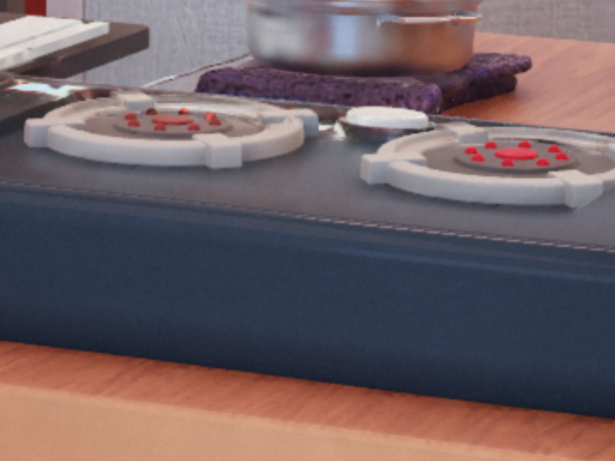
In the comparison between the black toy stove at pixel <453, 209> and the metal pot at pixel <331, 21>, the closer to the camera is the black toy stove.
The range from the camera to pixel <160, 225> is 90.2 centimetres.
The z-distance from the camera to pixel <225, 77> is 125.4 centimetres.
